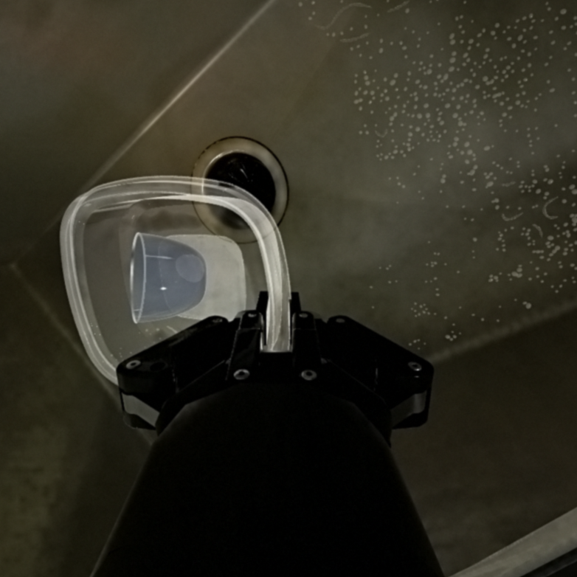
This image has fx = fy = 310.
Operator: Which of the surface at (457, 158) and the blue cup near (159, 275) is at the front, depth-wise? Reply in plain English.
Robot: That would be the blue cup near (159, 275).
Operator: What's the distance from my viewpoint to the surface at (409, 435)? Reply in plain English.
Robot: Close to 287 mm.
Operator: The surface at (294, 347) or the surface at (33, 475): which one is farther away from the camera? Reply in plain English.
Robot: The farther one is the surface at (33, 475).
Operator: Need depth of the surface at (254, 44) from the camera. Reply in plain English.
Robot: Estimated at 267 mm.
